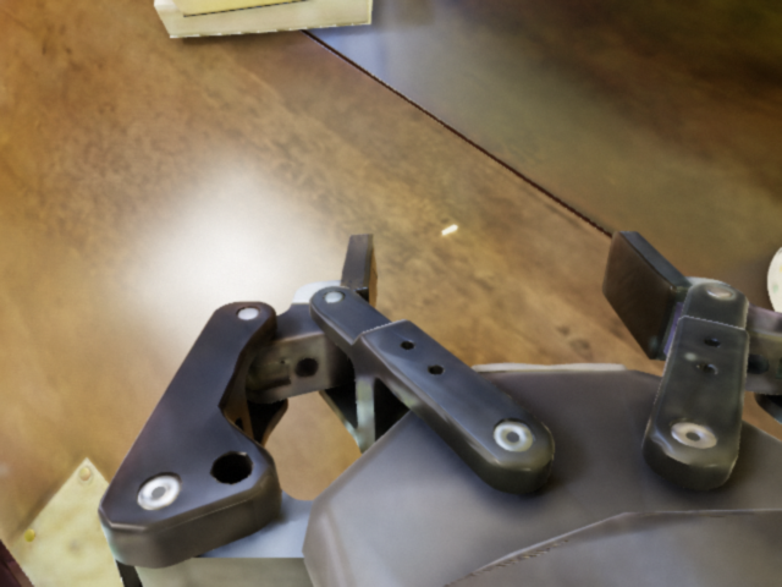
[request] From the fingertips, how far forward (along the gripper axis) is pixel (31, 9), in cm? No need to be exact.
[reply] 26
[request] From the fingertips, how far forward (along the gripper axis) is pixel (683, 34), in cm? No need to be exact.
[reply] 16
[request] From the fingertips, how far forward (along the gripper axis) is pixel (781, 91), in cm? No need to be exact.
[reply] 13
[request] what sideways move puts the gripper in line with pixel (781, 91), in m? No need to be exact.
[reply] 0.17 right
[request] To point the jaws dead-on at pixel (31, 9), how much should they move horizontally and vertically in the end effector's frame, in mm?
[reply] 282 left, 68 up
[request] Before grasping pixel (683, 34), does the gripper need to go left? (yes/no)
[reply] No
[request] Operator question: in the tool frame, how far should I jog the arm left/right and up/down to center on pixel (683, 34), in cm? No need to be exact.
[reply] 13 right, 6 up
